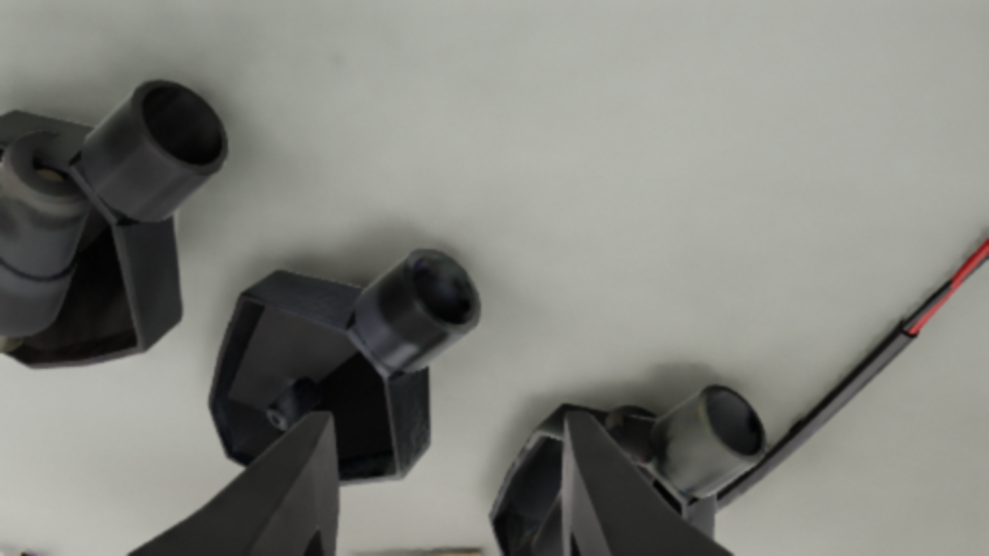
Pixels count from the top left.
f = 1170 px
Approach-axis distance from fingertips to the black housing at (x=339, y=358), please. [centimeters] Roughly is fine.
9
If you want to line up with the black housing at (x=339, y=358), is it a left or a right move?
left
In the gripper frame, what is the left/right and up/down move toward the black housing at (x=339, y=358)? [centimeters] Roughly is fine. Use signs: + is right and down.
(-3, 5)
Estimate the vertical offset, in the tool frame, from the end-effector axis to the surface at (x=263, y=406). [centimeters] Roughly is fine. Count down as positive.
7
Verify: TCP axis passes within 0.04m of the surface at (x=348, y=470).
no
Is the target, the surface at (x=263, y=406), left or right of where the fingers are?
left
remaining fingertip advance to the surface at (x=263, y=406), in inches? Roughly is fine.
4
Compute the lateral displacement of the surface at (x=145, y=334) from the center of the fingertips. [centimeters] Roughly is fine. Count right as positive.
-5
